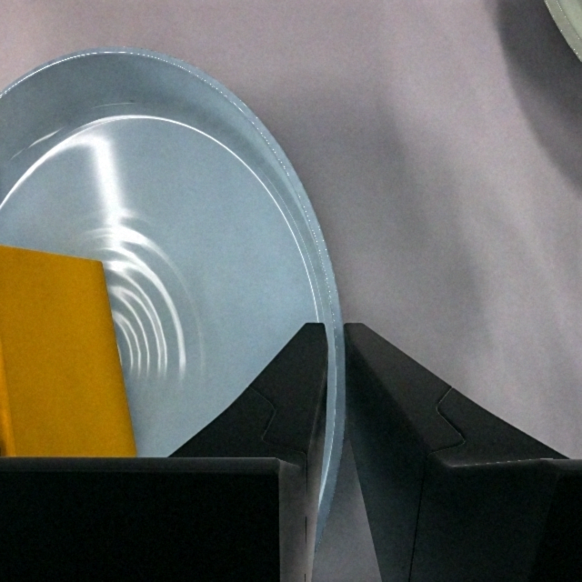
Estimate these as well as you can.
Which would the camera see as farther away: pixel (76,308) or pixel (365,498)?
pixel (76,308)

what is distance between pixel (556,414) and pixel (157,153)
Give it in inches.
~5.1 inches

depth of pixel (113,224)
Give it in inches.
~6.4 inches

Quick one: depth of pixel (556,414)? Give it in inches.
~4.6 inches

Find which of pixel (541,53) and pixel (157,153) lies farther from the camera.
pixel (157,153)

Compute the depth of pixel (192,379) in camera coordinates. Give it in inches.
~5.7 inches

